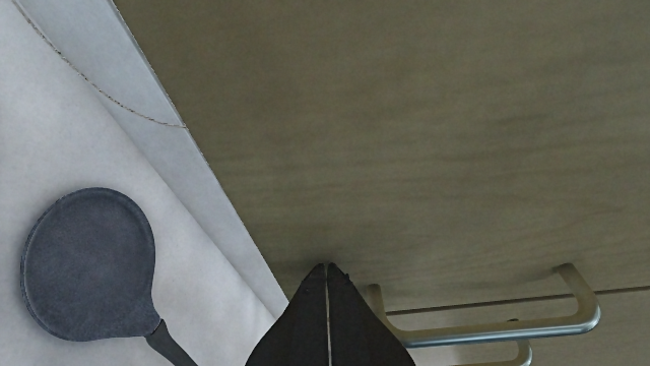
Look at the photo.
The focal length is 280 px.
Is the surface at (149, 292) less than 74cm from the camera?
yes
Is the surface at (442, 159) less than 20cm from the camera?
yes
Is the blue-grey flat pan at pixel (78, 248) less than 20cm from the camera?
no
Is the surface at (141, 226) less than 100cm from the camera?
yes
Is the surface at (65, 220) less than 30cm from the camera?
no
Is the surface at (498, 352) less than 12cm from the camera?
no
